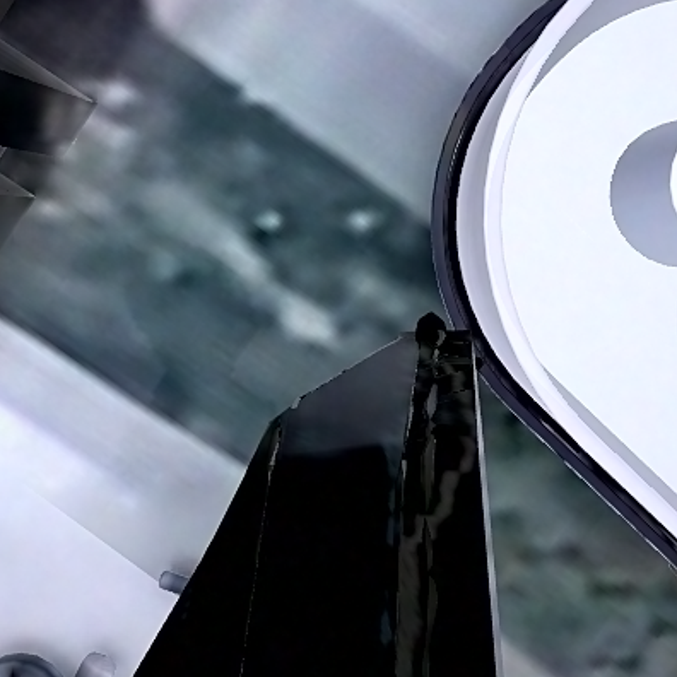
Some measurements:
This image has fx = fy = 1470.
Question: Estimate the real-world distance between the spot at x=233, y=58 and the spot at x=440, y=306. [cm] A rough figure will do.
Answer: roughly 6cm

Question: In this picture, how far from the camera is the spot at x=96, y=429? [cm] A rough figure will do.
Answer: roughly 27cm

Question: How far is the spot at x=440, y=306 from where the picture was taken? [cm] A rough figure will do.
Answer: roughly 26cm

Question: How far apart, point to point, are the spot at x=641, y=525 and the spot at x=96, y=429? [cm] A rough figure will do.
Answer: roughly 10cm

